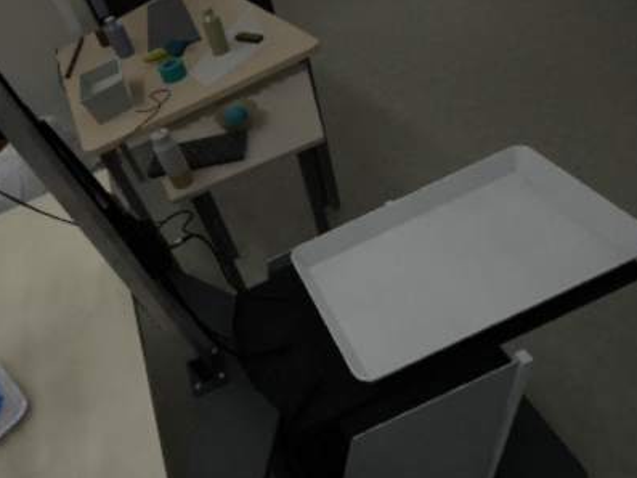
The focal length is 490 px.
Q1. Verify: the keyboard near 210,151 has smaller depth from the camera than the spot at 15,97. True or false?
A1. False

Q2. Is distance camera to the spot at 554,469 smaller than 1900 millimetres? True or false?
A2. True

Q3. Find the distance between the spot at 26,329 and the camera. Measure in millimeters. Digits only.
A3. 946

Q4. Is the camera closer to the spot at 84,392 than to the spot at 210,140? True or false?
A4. True

